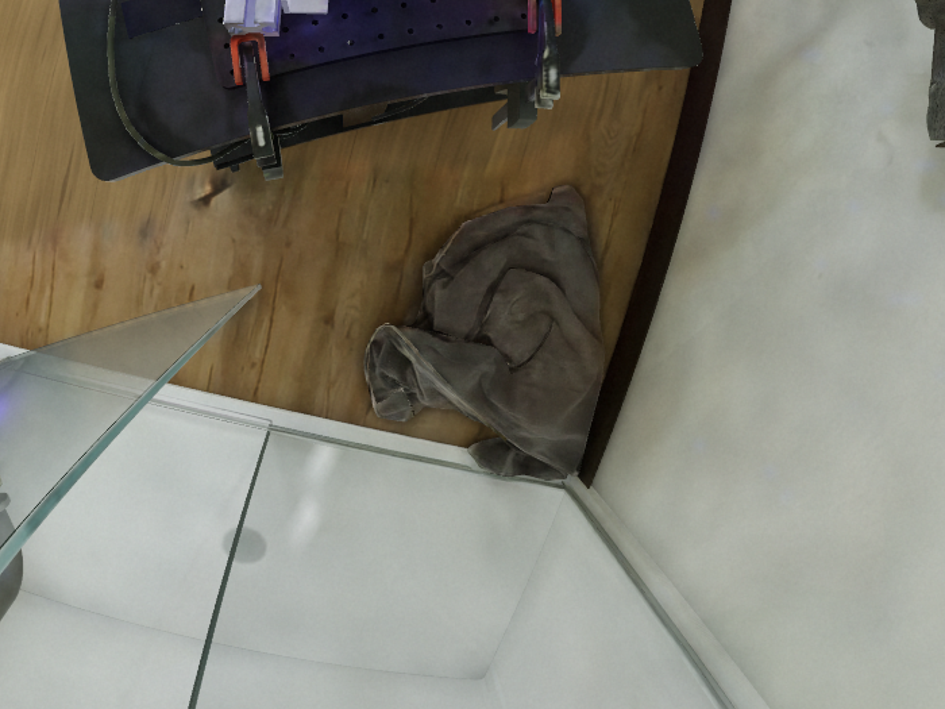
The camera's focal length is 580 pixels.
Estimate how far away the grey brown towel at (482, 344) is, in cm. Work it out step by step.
True size ≈ 57.0 cm
Edge pixels: (473, 218), (492, 472)
Size in the image = √((492 - 473)² + (472 - 218)²) = 255 px
Depth = focal length · true size / size in the image = 580 · 57.0 / 255 = 129.6 cm
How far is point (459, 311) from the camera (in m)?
1.18
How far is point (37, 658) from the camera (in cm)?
118.7
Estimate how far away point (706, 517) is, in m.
0.89
